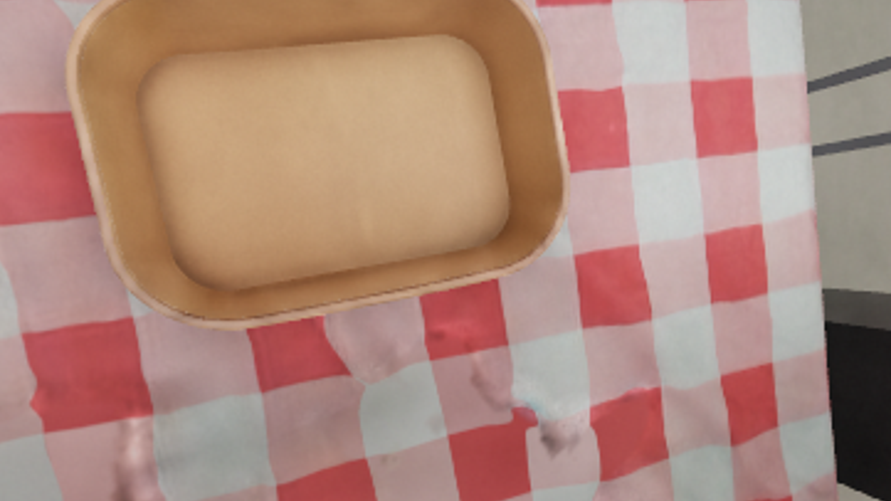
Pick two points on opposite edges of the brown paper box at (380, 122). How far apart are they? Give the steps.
True span ≈ 16.6 cm
Opposite edges: (86, 172), (557, 93)
Span in pixels = √((557 - 86)² + (172 - 93)²) = 478 px
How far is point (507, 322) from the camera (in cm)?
29.2
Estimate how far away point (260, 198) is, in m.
0.244
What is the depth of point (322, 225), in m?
0.253
